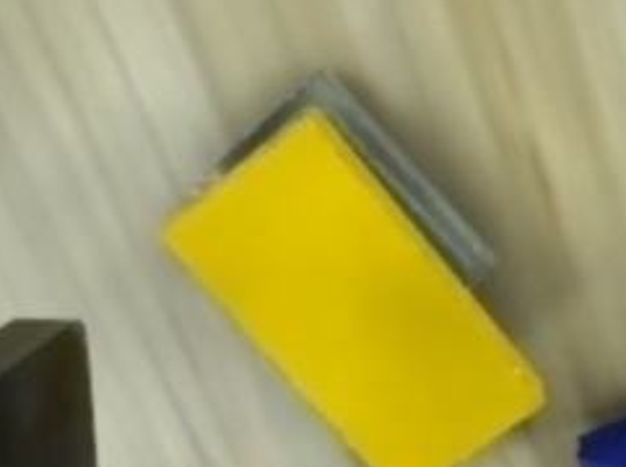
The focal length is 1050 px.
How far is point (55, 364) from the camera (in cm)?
11.1
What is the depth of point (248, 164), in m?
0.17
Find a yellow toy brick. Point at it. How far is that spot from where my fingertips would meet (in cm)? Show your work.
Where the fingertips would meet: pixel (455, 368), depth ≈ 13.4 cm
Yellow toy brick: pixel (313, 291), depth ≈ 17.3 cm
Forward = object depth − fingertip depth = 17.3 − 13.4 = 3.9 cm
Right of the fingertips ≈ -2.4 cm
Down from the fingertips ≈ -0.8 cm
Straight-line distance = √(forward² + right² + down²) = √(3.9² + (-2.4)² + (-0.8)²) = 4.6 cm
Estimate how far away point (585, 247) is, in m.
0.20
